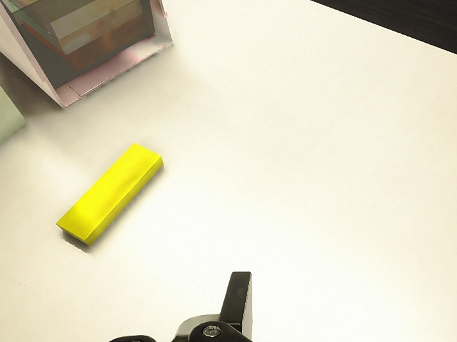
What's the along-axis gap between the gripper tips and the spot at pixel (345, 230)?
Roughly 11.5 centimetres.
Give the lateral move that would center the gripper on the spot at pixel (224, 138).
Left: 7.1 centimetres.
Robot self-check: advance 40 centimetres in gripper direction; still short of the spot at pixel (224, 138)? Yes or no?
No.
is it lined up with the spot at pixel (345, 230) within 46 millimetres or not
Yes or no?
Yes.
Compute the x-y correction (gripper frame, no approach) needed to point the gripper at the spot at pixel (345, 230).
Right: 1.4 centimetres, down: 2.0 centimetres.
